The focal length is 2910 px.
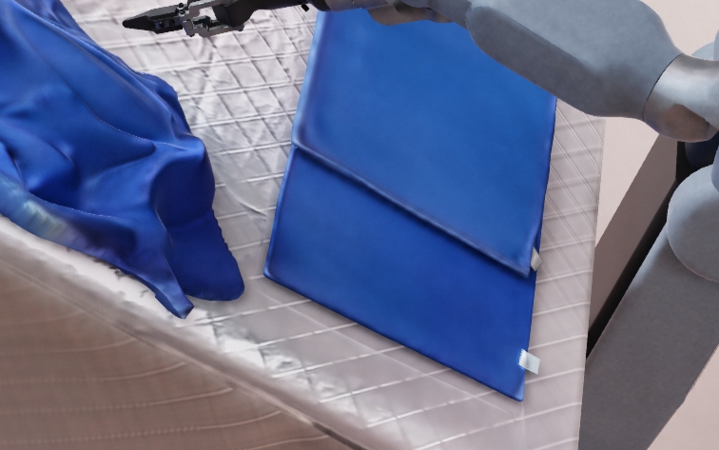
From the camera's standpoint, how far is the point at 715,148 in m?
3.059

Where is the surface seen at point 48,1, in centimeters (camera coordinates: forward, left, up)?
(278.1, 29.8, 21.4)

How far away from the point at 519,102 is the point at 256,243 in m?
0.476

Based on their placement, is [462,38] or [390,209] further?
[462,38]

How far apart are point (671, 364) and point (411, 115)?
43.4 cm

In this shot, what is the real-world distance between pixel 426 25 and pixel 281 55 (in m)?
0.216

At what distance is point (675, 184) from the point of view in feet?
10.075

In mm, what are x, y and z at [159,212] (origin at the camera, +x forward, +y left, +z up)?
(2688, 185, 11)

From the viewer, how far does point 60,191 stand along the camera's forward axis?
2650 millimetres

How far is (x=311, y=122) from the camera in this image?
2.920m

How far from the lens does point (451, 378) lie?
2811 mm

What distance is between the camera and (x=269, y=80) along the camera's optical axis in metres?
2.953

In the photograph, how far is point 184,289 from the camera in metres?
2.678

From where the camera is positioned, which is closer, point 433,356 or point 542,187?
point 433,356

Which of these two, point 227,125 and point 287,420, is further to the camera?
point 227,125

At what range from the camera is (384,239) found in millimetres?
2882

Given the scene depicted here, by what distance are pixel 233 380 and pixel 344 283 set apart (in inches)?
8.22
